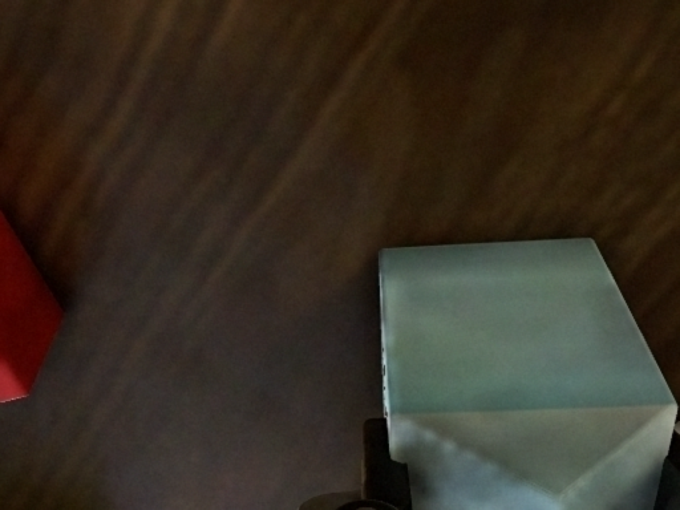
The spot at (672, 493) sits 0.14 m from the camera.
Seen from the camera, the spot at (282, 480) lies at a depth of 0.22 m.
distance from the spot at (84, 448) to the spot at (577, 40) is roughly 0.16 m
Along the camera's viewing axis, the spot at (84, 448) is 0.21 m out.
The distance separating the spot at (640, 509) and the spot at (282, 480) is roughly 0.11 m.
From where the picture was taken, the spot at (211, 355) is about 0.20 m away.
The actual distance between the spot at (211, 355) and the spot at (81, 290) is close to 0.03 m.
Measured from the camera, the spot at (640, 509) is 0.14 m away.
